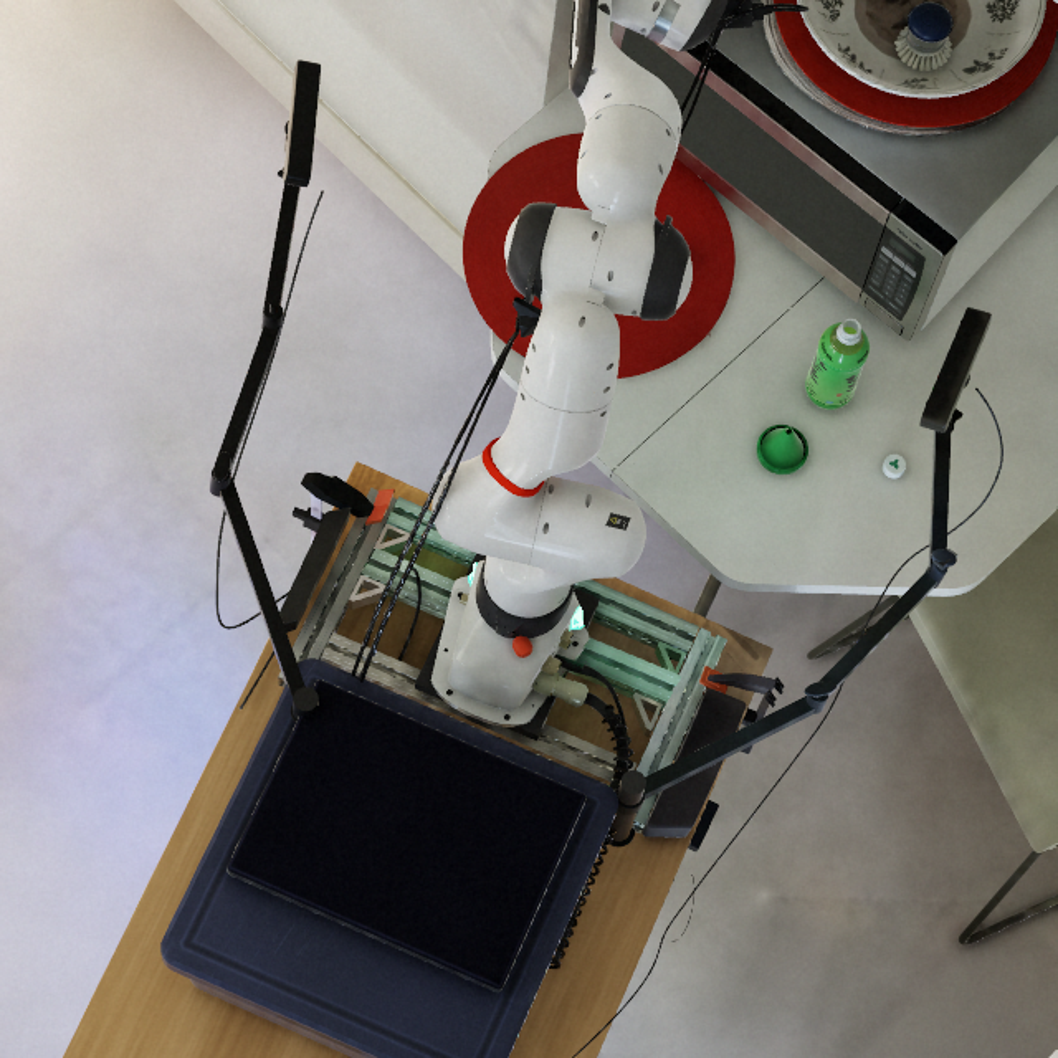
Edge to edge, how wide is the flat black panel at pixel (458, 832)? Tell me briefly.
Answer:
About 0.36 meters across.
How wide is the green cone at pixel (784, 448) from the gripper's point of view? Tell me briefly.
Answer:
About 0.07 meters, judging by the image.
